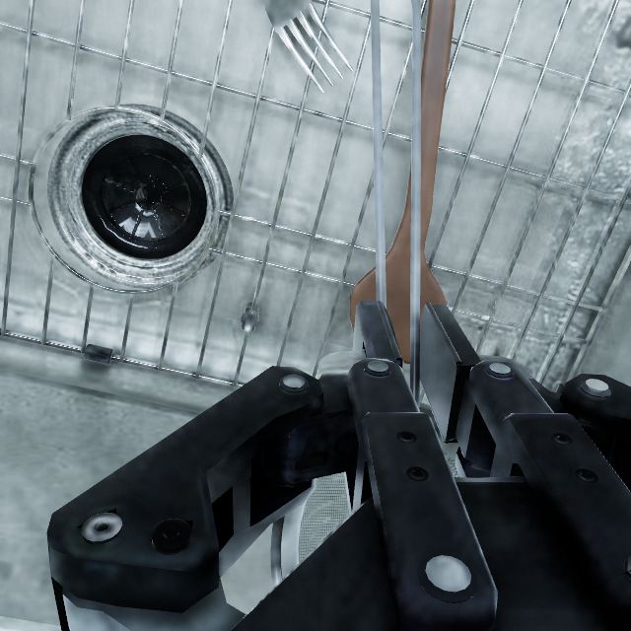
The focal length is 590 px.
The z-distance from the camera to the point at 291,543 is 14.0 cm.
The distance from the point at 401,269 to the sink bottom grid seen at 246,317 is 11.0 cm.
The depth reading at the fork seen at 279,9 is 33.8 cm.
